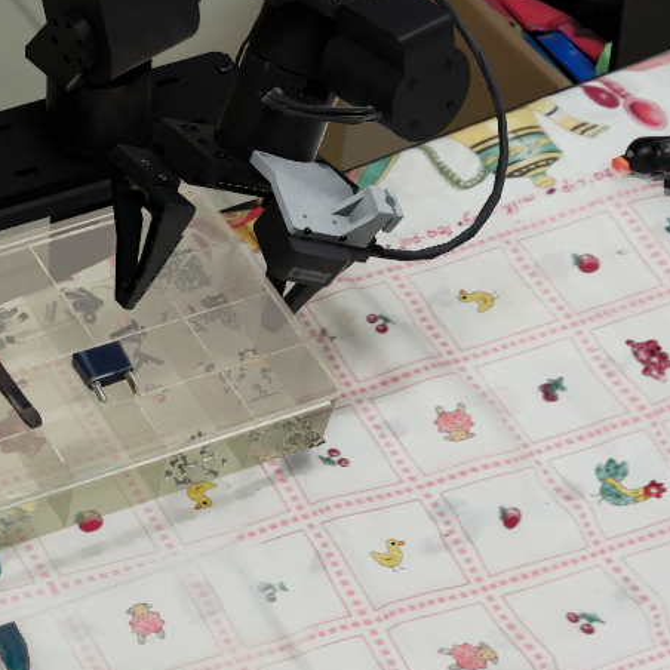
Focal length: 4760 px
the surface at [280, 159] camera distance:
2.60 meters
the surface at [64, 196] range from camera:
2.82 meters
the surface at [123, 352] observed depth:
2.60 meters
